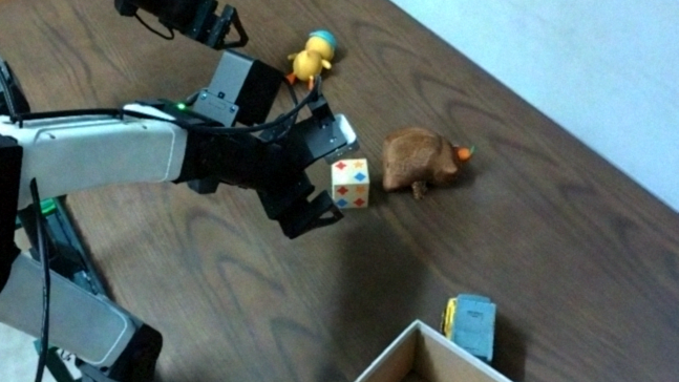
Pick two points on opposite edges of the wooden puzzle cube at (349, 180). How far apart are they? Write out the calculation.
True size ≈ 6.9 cm
Opposite edges: (349, 159), (351, 207)
Size in pixels = sqrt((351 - 349)^2 + (207 - 159)^2) = 48 px
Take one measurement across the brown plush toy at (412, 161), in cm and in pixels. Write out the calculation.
True size ≈ 11.3 cm
Opposite edges: (382, 151), (457, 176)
Size in pixels = sqrt((457 - 382)^2 + (176 - 151)^2) = 79 px
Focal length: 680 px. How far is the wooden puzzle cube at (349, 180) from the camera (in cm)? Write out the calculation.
Distance = focal length * true size / size in pixels = 680 * 6.9 / 48 = 97.8 cm
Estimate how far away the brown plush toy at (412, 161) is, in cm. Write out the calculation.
Distance = focal length * true size / size in pixels = 680 * 11.3 / 79 = 97.3 cm
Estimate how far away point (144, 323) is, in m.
0.670
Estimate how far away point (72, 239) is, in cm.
96.8
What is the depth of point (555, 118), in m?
1.062
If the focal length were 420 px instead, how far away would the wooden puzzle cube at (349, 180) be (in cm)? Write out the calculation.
Distance = focal length * true size / size in pixels = 420 * 6.9 / 48 = 60.4 cm
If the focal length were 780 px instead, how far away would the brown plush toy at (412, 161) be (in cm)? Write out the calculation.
Distance = focal length * true size / size in pixels = 780 * 11.3 / 79 = 111.6 cm
